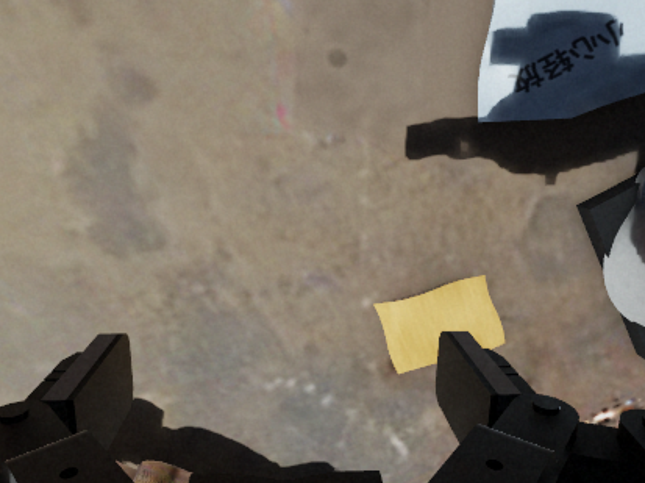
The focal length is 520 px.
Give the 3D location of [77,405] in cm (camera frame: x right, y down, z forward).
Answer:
(-5.0, 3.4, 10.5)

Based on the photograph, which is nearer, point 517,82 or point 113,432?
point 113,432

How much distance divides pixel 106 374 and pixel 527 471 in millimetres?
93

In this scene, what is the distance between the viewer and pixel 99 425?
117 mm

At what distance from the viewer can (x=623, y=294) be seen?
470 millimetres

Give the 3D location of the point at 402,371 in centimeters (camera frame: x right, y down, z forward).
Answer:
(7.8, 12.8, 51.1)

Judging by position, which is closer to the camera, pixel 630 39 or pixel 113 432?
pixel 113 432

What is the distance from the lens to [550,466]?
0.081m

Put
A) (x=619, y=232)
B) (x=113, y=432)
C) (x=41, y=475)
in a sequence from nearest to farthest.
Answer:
(x=41, y=475)
(x=113, y=432)
(x=619, y=232)

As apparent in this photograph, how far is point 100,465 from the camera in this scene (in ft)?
0.245

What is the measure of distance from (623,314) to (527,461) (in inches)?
19.13

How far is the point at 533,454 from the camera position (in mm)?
80

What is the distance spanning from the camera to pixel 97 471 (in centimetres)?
7.3

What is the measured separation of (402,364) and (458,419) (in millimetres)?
390

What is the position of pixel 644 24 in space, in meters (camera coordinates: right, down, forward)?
(0.247, -0.167, 0.409)

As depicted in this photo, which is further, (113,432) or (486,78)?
(486,78)

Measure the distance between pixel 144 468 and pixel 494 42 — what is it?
1.538ft

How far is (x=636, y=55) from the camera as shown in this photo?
1.357 ft

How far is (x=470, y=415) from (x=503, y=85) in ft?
1.201

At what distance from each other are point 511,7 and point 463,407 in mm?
374

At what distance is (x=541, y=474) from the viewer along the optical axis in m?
0.075

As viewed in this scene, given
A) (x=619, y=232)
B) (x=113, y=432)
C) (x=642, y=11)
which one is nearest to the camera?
(x=113, y=432)

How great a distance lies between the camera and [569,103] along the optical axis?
1.383ft
